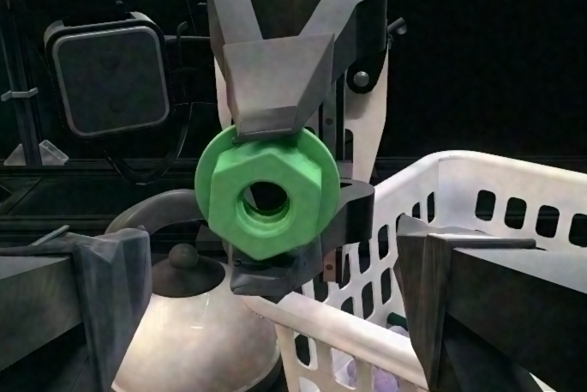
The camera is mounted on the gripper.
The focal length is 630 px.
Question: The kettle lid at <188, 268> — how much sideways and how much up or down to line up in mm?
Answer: left: 68 mm and down: 155 mm

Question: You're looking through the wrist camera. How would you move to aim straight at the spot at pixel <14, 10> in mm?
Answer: left: 106 mm and up: 20 mm

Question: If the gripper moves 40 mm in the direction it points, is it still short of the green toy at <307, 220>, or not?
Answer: no

